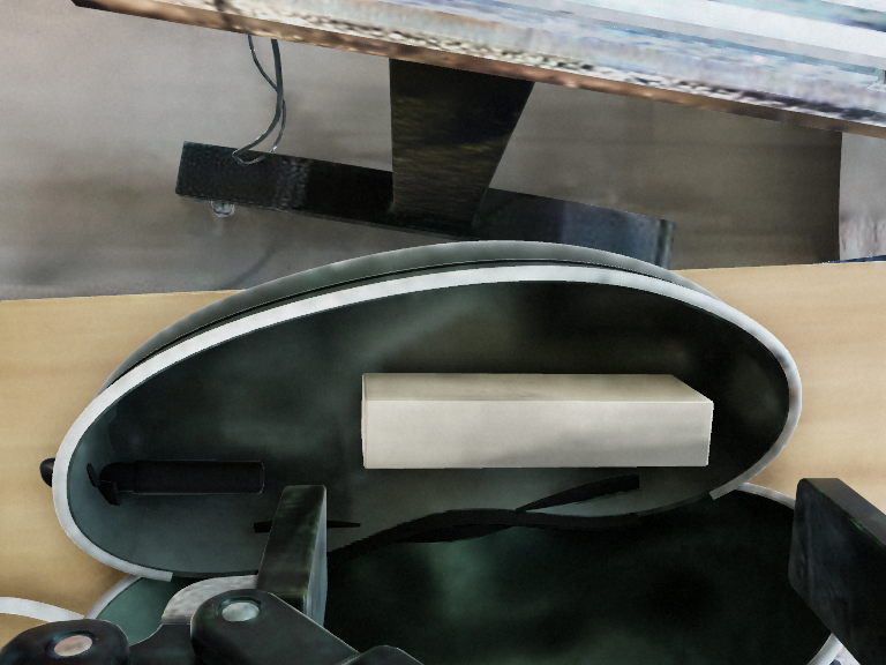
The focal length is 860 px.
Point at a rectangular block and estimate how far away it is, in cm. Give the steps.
Pixel: (479, 426)
Edges: (362, 420), (711, 420)
Span in pixels = 711 - 362 = 349 px
Physical span: about 7.5 cm
Distance from the camera = focal length * physical span / span in pixels = 860 * 7.5 / 349 = 18.5 cm
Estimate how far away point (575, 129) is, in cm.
117.7
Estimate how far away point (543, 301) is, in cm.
19.7
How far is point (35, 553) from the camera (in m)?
0.207
